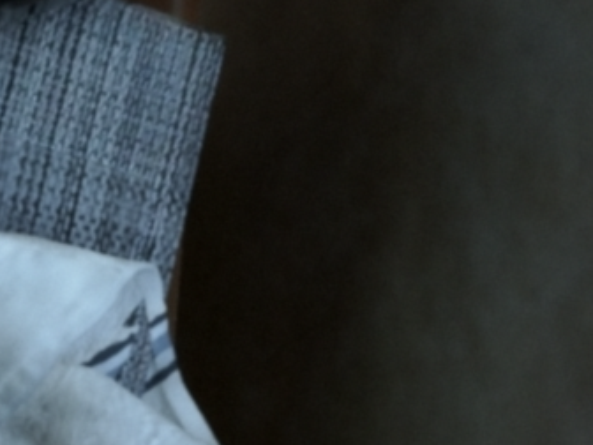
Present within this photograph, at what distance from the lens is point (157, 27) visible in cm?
21.5

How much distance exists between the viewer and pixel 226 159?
460 millimetres

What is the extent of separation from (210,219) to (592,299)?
300 mm

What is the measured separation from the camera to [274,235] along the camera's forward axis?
1.241 ft

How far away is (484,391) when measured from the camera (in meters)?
0.223

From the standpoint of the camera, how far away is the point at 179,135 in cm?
21.4

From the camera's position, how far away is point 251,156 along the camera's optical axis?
423mm

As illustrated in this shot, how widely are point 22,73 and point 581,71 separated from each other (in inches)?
5.20

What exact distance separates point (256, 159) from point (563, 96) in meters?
0.216

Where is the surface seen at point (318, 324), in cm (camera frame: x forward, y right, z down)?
(32.2, 0.8, 3.9)

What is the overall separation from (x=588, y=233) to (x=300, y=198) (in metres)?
0.171

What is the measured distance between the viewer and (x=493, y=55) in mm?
245

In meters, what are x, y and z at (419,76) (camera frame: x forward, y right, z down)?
(0.281, 0.038, -0.046)

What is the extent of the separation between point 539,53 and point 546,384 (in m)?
0.084

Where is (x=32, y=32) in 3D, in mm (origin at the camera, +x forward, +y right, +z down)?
(203, -64, -45)

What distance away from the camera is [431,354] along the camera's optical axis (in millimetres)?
249

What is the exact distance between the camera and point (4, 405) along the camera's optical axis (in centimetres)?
18.5
